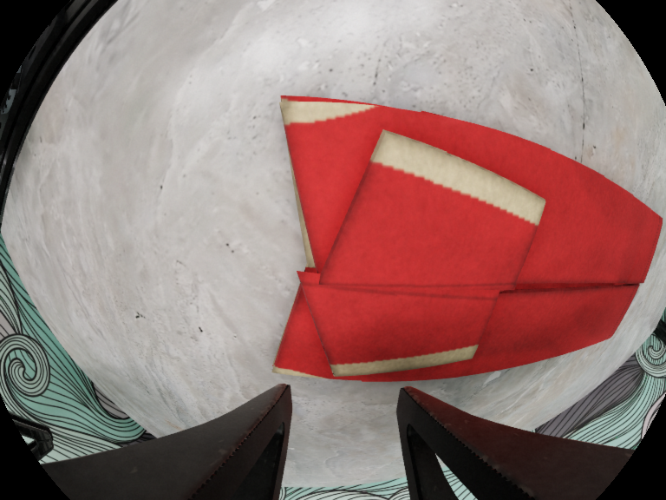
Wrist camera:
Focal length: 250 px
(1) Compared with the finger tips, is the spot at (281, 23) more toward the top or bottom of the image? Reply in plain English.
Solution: The spot at (281, 23) is nearer the top of the image than the finger tips.
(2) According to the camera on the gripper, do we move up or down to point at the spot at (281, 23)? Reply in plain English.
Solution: In the picture, up.
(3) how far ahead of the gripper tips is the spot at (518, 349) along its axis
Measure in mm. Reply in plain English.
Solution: About 73 mm along the axis.
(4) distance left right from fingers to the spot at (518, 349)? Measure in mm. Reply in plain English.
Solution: Should be 143 mm right.
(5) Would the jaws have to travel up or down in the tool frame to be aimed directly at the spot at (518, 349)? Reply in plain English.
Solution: Shift down.
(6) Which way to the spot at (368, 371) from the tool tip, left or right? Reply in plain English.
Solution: It's right for the spot at (368, 371).
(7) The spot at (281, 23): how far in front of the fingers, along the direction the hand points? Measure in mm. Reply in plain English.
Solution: Close to 24 mm.
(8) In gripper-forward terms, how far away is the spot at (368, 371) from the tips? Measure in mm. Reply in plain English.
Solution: Estimated 71 mm.
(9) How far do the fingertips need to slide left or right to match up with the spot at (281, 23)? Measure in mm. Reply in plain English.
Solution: My estimate is 28 mm left.
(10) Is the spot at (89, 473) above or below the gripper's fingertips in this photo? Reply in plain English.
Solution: In the photo, the spot at (89, 473) is below the gripper's fingertips.
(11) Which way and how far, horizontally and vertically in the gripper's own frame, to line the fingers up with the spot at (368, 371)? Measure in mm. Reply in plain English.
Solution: Go 19 mm right and 35 mm down.
